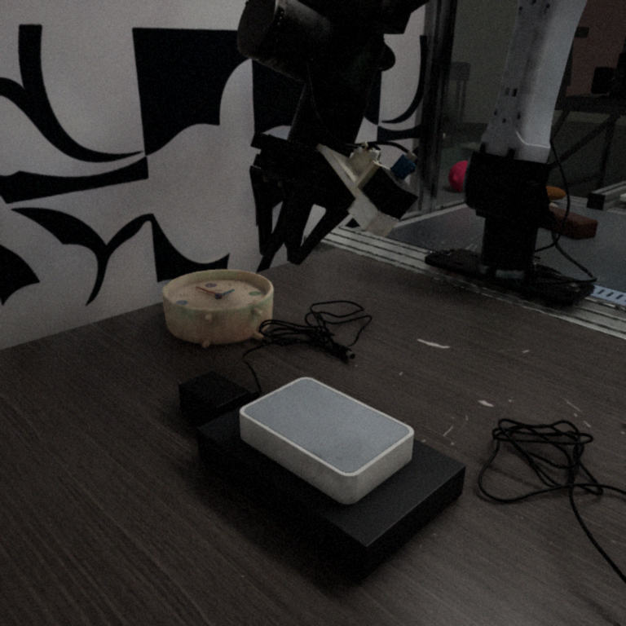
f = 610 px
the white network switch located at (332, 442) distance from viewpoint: 379 mm
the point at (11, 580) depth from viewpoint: 339 mm
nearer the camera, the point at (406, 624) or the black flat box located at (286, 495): the point at (406, 624)
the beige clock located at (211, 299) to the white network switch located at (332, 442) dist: 275 mm
